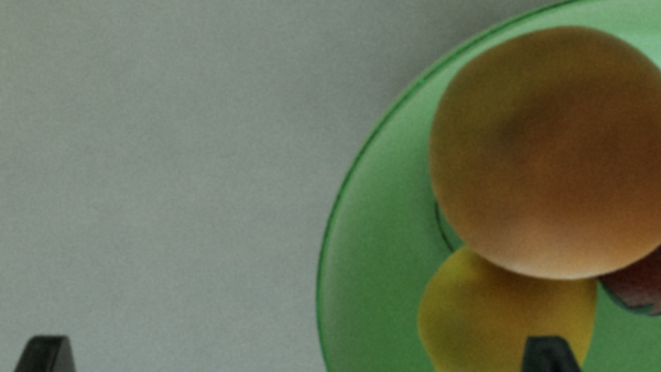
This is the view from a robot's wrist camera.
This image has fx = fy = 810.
The distance from the orange fruit at pixel 556,198 to the surface at 562,134 is 1.5 cm.
In this image, the depth of the surface at 590,228 is roughly 20.1 cm.
The estimated depth of the surface at 462,301 from the camera is 24.7 cm.
The orange fruit at pixel 556,198 appears at a camera distance of 19.9 cm.
The real-world distance between the surface at 114,318 and the surface at 292,154 is approximately 9.2 cm.
